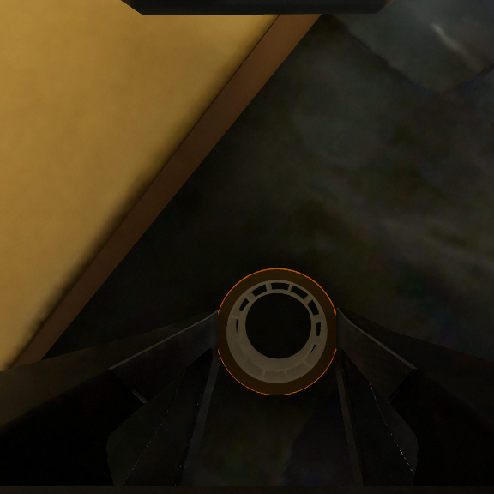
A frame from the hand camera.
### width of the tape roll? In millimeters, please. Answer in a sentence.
Width-wise, the tape roll comes in at 40 mm.

